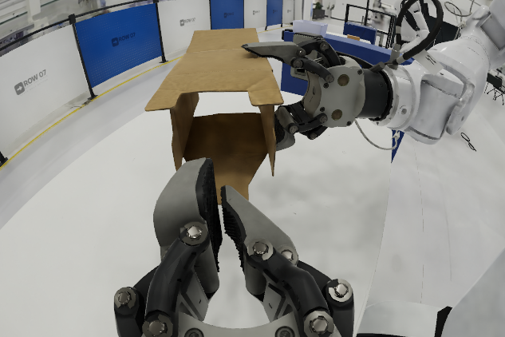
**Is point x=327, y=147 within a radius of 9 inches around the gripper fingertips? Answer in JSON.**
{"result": false}

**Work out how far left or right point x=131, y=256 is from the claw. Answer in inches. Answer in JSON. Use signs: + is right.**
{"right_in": -5.2}

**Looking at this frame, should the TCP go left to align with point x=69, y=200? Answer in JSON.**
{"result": true}

